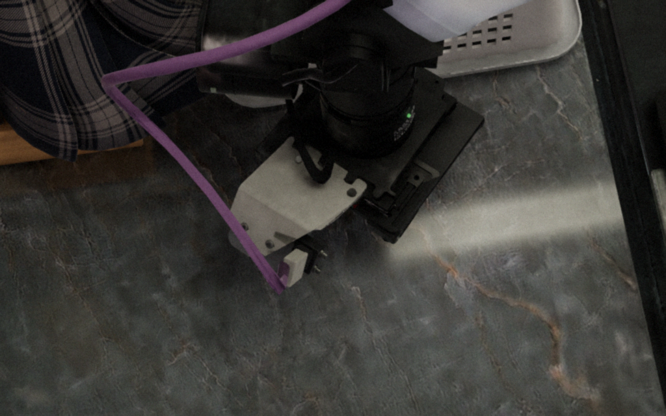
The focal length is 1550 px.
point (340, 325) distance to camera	40.7 in
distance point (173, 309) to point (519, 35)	12.1 in
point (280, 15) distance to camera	33.5 in
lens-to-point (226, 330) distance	40.7 in
